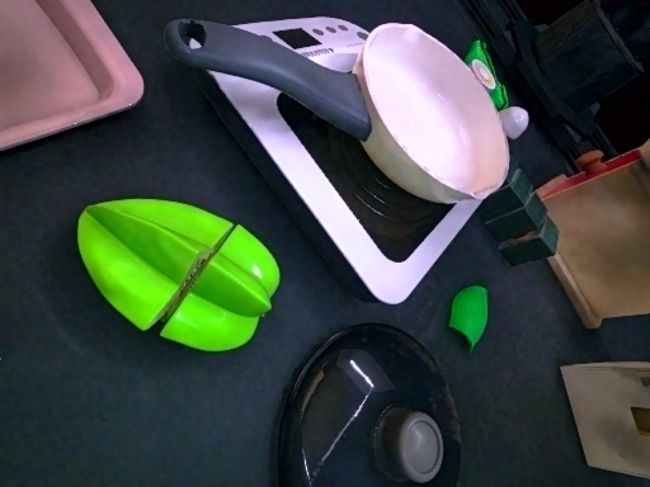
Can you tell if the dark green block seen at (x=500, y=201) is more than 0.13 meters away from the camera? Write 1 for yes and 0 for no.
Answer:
1
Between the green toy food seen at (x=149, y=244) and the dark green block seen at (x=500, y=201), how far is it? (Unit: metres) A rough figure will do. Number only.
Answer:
0.27
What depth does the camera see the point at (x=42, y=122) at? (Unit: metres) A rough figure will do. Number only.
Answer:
0.12
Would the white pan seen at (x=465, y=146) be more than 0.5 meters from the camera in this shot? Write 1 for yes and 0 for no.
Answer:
0
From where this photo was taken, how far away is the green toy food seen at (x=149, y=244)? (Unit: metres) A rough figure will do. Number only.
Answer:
0.10
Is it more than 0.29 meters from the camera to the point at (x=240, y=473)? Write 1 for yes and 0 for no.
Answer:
0
